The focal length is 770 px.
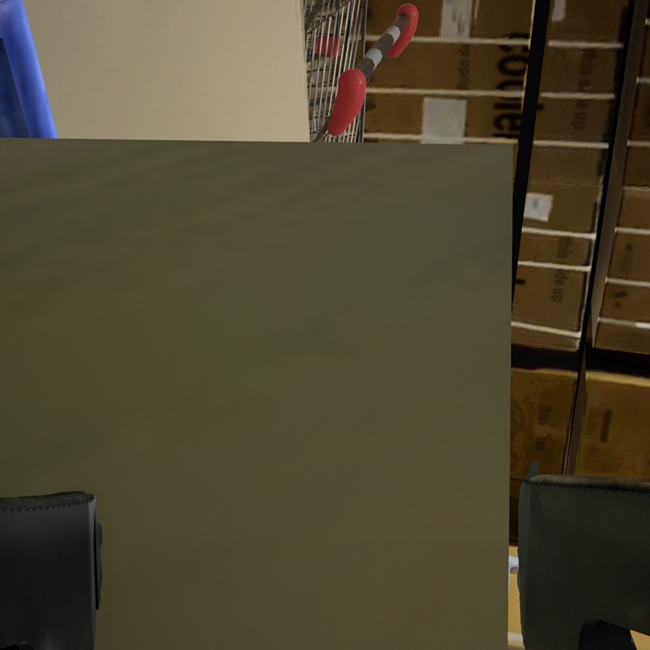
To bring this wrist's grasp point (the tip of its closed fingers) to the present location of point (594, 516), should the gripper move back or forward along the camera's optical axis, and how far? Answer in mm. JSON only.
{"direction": "back", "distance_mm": 22}

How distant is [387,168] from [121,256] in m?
0.065

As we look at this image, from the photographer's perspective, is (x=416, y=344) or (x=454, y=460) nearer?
(x=454, y=460)

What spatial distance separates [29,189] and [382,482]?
0.409 feet

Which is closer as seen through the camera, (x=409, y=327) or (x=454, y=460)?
(x=454, y=460)

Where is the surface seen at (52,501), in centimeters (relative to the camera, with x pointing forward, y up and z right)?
(6.3, -1.5, -2.3)

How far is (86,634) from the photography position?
0.071m

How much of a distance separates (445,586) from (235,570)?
0.022m

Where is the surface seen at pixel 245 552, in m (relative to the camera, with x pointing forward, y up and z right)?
(0.083, -0.025, -0.009)

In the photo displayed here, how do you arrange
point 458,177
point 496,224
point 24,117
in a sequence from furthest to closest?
point 24,117
point 458,177
point 496,224

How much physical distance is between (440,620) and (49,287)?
93 millimetres

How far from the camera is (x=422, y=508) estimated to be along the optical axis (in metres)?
0.087

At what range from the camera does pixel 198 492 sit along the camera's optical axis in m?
0.091

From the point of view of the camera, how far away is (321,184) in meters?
0.169

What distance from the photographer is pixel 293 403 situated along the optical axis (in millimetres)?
105

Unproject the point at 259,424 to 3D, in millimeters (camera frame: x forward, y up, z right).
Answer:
(101, -13, -9)

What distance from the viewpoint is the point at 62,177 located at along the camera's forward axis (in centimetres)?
18.2

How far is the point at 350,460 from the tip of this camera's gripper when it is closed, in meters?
0.017

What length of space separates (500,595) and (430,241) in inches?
3.10

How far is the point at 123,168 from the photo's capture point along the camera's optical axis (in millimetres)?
185

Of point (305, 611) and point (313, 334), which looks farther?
point (313, 334)

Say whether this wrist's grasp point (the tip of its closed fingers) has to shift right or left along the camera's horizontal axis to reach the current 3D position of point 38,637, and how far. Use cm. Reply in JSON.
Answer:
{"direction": "left", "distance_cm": 2.1}

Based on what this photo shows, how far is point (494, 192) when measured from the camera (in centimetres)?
16.0

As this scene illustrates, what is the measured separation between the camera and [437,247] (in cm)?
14.1

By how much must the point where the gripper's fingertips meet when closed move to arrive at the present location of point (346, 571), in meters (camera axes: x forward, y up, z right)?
(0.001, -0.003, 0.004)

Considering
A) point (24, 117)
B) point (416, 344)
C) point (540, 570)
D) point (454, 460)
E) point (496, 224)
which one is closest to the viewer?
point (540, 570)

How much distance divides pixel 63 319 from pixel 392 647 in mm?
80
